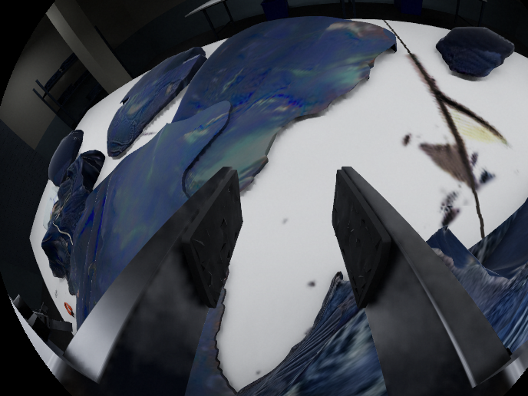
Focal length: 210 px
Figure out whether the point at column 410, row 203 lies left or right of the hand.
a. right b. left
a
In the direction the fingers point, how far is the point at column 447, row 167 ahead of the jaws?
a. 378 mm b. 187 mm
b
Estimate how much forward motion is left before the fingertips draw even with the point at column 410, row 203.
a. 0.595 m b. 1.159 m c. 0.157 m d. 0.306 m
c
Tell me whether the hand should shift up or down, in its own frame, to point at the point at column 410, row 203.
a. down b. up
a
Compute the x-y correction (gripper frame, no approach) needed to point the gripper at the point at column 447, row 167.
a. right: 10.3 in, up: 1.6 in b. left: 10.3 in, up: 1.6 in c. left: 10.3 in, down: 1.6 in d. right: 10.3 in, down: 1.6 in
d
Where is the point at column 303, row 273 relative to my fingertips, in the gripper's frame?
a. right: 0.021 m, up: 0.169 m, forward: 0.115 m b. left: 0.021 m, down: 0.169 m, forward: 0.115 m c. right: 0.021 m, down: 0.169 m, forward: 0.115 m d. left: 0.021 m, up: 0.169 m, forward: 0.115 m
c
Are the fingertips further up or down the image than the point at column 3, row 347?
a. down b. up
b
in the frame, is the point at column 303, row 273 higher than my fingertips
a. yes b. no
b
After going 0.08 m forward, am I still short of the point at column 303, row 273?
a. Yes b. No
a
